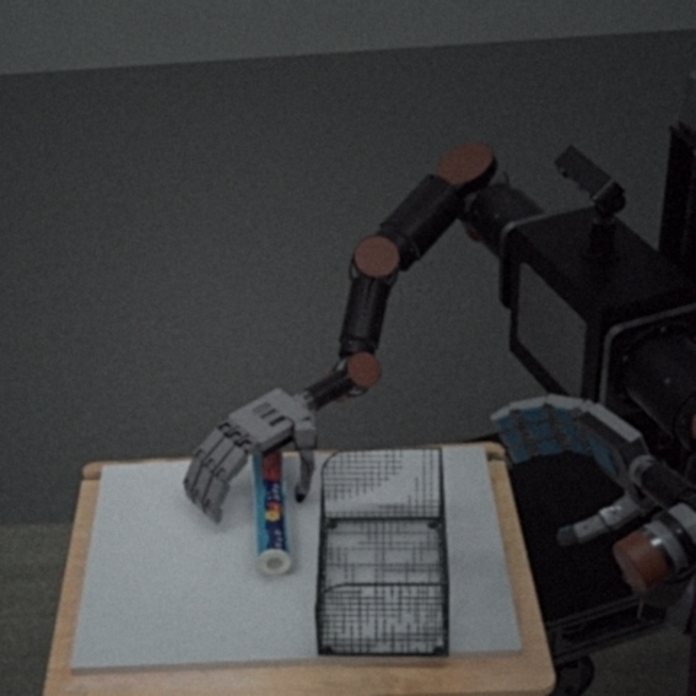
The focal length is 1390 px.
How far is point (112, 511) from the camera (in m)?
2.521
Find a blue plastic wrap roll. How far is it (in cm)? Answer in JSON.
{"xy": [271, 534], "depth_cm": 235.1}
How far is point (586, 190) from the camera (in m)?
2.293
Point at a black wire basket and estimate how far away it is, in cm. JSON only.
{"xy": [438, 650], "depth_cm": 217.5}
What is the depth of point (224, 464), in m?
2.403
